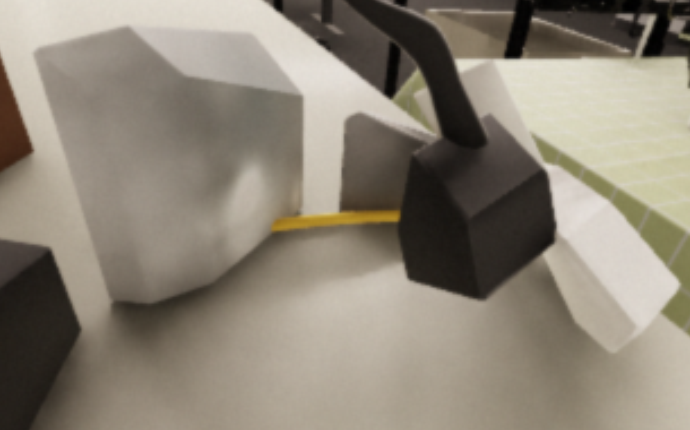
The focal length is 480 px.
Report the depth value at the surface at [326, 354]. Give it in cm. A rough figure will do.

14 centimetres

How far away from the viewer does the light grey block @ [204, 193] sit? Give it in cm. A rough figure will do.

15 centimetres

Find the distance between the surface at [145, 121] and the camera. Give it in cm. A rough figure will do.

13 centimetres

